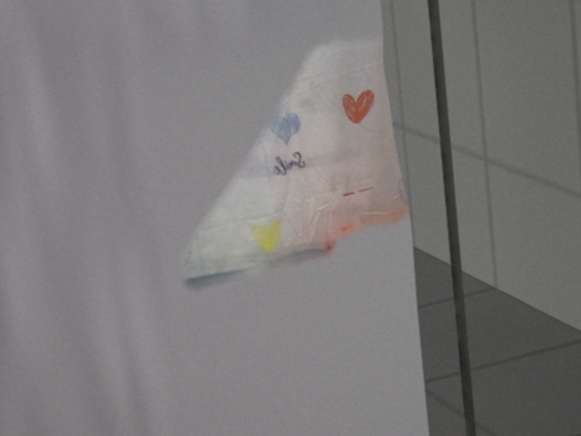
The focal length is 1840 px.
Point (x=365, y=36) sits 4.2 m from the camera.
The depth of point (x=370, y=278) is 4.3 m.
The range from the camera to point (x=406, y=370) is 4.4 m.
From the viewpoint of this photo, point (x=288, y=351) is 4.2 m away.
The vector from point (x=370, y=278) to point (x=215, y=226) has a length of 0.4 m.
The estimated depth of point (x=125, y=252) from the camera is 4.0 m.
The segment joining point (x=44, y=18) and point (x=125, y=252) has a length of 0.5 m.
